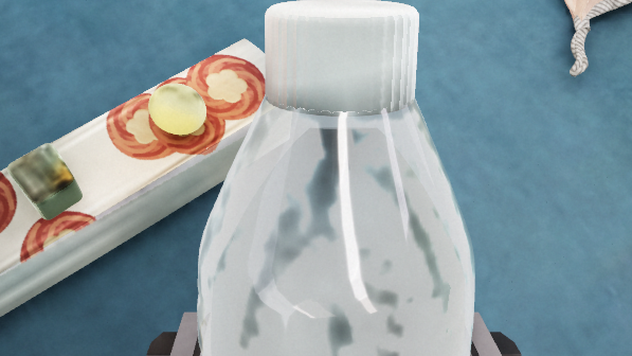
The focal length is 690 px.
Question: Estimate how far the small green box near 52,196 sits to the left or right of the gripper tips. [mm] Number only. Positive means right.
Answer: -105

